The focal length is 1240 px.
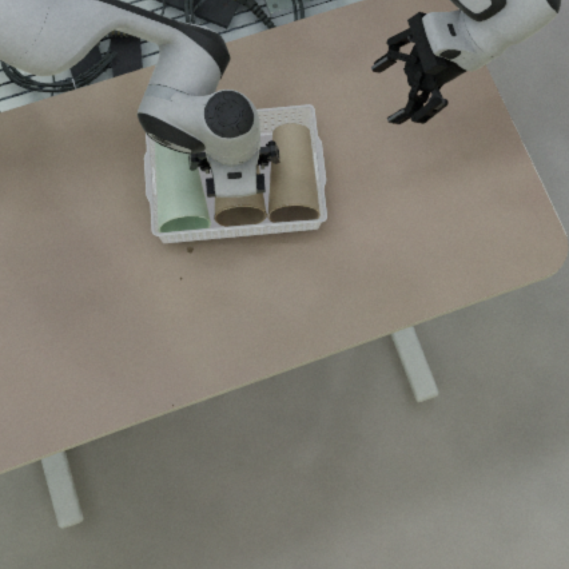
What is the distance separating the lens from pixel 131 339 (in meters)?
2.057

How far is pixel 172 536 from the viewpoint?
2.880m

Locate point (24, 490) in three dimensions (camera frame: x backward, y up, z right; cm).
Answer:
(-291.1, -46.7, -59.2)

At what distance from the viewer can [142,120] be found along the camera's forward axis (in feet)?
5.873

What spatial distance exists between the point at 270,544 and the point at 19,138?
1.180 metres

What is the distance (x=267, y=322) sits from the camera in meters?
2.065

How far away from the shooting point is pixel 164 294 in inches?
81.87

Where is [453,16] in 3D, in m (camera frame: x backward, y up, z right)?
(-1.797, 0.394, 0.249)

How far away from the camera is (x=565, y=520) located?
2.885 meters

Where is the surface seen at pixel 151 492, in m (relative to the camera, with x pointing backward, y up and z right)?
(-2.909, -0.470, -0.303)

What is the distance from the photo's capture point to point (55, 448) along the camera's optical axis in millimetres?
2007

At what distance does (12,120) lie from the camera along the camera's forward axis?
2.173 m

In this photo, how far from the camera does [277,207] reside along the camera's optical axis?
2.037 m

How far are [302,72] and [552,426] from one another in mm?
1191

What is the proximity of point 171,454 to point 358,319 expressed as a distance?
1.005 m
